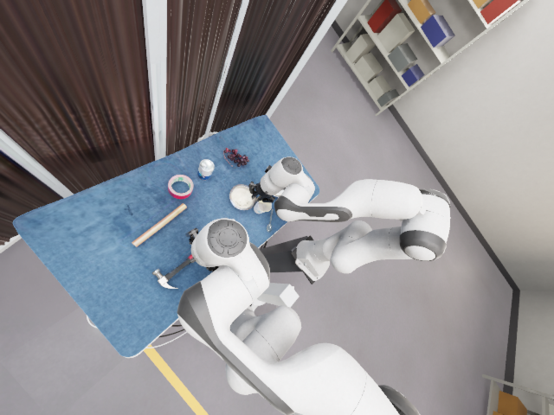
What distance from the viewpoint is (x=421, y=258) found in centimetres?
54.4

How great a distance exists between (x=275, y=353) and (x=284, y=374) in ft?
0.960

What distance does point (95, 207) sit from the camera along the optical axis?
2.611 ft

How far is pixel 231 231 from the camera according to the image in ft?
1.212

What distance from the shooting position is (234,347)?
335mm

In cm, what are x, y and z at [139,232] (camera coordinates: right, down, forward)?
(-54.8, 9.9, 83.8)

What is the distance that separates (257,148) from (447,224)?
95.2 centimetres

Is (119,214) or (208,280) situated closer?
(208,280)

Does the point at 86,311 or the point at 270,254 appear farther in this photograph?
the point at 270,254

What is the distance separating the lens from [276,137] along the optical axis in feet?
4.272

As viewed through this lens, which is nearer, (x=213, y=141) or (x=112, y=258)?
(x=112, y=258)

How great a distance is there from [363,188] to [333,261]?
351 mm

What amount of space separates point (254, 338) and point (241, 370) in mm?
293

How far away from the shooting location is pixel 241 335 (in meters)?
0.691

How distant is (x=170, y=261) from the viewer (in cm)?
85.8

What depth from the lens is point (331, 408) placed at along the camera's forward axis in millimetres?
302

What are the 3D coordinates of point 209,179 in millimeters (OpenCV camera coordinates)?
(-333, -138, 1030)

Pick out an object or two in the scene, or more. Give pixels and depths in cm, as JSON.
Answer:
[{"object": "red tape roll", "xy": [189, 193], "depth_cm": 92.2}, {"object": "wooden rolling pin", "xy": [154, 229], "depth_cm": 84.2}]
